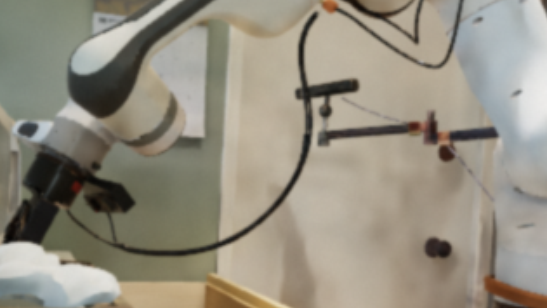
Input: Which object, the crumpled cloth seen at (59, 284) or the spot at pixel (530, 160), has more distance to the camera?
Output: The spot at pixel (530, 160)
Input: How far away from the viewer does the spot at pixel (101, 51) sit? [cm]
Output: ~65.6cm
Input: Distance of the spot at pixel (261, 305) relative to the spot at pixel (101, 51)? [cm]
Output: ~66.9cm
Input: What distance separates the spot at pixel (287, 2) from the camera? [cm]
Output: ~75.2cm
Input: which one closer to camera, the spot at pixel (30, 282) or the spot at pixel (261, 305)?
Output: The spot at pixel (30, 282)
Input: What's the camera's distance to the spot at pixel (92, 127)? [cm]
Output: ~75.2cm
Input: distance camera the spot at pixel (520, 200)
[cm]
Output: ~77.5cm
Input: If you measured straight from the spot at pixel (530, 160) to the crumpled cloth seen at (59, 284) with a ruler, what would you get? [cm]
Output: ~52.8cm
